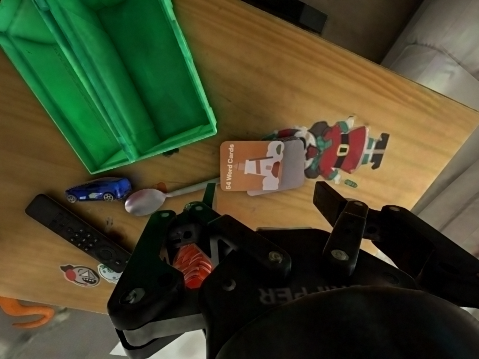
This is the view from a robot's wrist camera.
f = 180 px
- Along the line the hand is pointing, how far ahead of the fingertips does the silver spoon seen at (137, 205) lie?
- ~0.06 meters.
